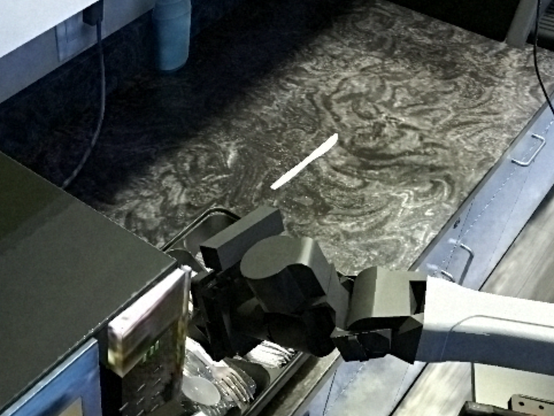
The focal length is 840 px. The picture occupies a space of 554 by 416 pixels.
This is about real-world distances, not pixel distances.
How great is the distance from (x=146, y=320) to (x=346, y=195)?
0.701 metres

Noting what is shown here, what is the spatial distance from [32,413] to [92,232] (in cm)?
18.0

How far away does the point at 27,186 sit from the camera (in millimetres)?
757

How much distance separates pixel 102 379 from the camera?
692 millimetres

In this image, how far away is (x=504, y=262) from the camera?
7.947 ft

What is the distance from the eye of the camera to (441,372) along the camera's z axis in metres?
2.103

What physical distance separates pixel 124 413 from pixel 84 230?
168 millimetres

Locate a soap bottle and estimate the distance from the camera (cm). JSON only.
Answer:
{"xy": [164, 23], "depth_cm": 145.7}

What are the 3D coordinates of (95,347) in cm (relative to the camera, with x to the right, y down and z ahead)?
(-14.2, 11.0, 64.1)

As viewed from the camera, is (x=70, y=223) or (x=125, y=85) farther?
(x=125, y=85)

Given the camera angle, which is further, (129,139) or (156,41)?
(156,41)

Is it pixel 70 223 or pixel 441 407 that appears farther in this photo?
pixel 441 407

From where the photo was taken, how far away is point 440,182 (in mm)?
1387

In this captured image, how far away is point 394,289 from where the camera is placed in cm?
78.1

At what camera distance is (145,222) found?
1238mm

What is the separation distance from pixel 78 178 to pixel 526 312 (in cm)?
76.1

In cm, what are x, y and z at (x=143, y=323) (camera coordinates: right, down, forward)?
(-11.0, 9.5, 67.4)

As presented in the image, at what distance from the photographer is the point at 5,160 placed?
30.74 inches
